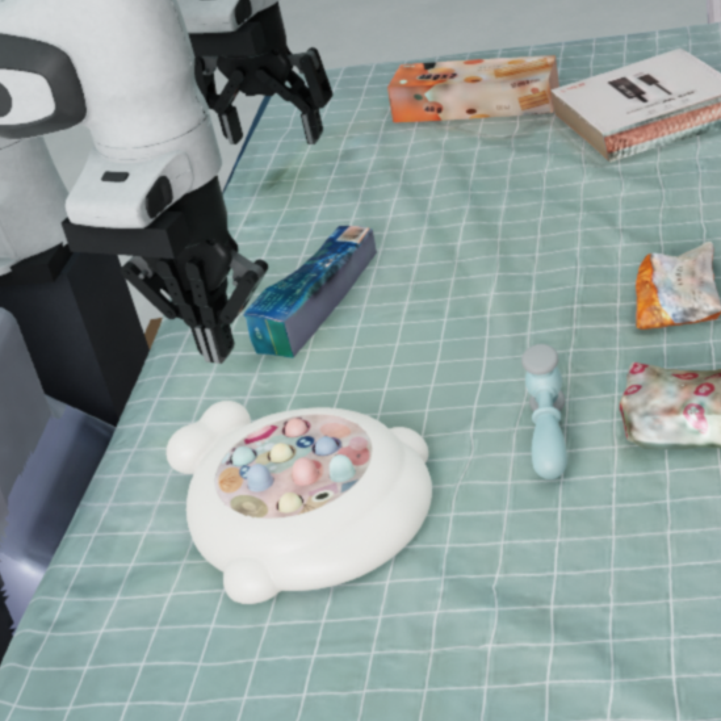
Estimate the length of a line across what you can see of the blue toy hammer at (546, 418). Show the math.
Actual size ≈ 13.0 cm
Endpoints: (539, 344), (553, 479)
Size in pixels = √((553 - 539)² + (479 - 344)²) = 136 px
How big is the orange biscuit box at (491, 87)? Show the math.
Actual size ≈ 23.1 cm
Endpoints: (388, 94), (559, 83)
Size in pixels = √((559 - 388)² + (94 - 83)²) = 171 px
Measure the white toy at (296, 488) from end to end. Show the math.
Actual size ≈ 21.5 cm
Endpoints: (186, 514), (428, 459)
Size in pixels = √((428 - 186)² + (514 - 459)²) = 248 px
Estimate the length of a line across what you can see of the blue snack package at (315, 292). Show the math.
Actual size ≈ 5.9 cm
Endpoints: (293, 273), (334, 308)
Size in pixels = √((334 - 293)² + (308 - 273)²) = 54 px
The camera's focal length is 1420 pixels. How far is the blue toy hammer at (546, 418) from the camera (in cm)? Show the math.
Depth = focal length · actual size / size in pixels = 1420 · 13.0 / 136 = 135.7 cm
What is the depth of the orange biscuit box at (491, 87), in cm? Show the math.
Depth = focal length · actual size / size in pixels = 1420 · 23.1 / 171 = 191.8 cm
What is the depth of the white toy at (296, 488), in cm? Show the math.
Depth = focal length · actual size / size in pixels = 1420 · 21.5 / 248 = 123.1 cm
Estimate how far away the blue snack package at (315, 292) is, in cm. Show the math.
Depth = focal length · actual size / size in pixels = 1420 · 5.9 / 54 = 155.1 cm
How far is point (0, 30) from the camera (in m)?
1.011
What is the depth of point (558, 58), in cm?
205.3
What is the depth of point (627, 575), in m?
1.154
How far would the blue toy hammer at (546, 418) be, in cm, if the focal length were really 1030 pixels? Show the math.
Depth = focal length · actual size / size in pixels = 1030 · 13.0 / 136 = 98.5 cm
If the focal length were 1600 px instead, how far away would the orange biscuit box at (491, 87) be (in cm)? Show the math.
Depth = focal length · actual size / size in pixels = 1600 · 23.1 / 171 = 216.1 cm
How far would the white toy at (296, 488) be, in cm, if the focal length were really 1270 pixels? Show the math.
Depth = focal length · actual size / size in pixels = 1270 · 21.5 / 248 = 110.1 cm
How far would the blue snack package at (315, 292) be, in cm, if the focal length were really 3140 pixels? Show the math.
Depth = focal length · actual size / size in pixels = 3140 · 5.9 / 54 = 343.1 cm
